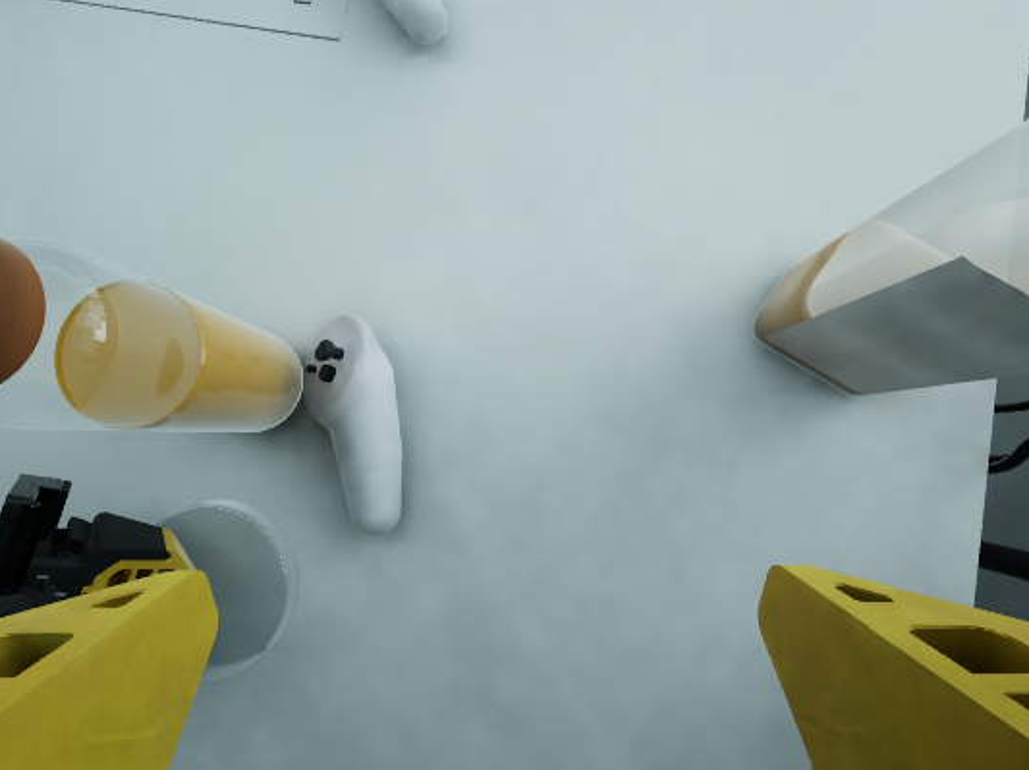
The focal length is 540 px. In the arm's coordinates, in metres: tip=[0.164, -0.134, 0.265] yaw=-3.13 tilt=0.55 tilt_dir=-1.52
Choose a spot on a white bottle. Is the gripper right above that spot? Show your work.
White bottle: at (896, 323)
Spot straight below the gripper: (492, 477)
Gap right in the picture: about 0.179 m
Gap up in the picture: about 0.073 m
Picture right, in the arm's axes = (cos(yaw), sin(yaw)) = (cos(-3.13), sin(-3.13)) = (-1.000, -0.012)
Picture up, in the arm's axes = (-sin(yaw), cos(yaw)) = (0.012, -1.000)
Move = gap right * picture right + gap up * picture up = 0.179 * (-1.000, -0.012) + 0.073 * (0.012, -1.000) = (-0.178, -0.075) m
Target = tip + move = (0.164, -0.134) + (-0.178, -0.075) = (-0.014, -0.209) m
Distance to move = sqrt((-0.178)^2 + (-0.075)^2) = 0.193 m
Lined up (within 0.02 m)? 0.193 >= 0.02, so no
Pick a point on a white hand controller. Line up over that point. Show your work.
White hand controller: at (358, 388)
Spot straight below the gripper: (492, 477)
Gap right in the picture: about -0.073 m
Gap up in the picture: about 0.053 m
Picture right, in the arm's axes = (cos(yaw), sin(yaw)) = (cos(-3.13), sin(-3.13)) = (-1.000, -0.012)
Picture up, in the arm's axes = (-sin(yaw), cos(yaw)) = (0.012, -1.000)
Move = gap right * picture right + gap up * picture up = -0.073 * (-1.000, -0.012) + 0.053 * (0.012, -1.000) = (0.074, -0.052) m
Target = tip + move = (0.164, -0.134) + (0.074, -0.052) = (0.238, -0.186) m
Distance to move = sqrt(0.074^2 + (-0.052)^2) = 0.090 m
Lined up to begin with (within 0.02 m)? 0.090 >= 0.02, so no
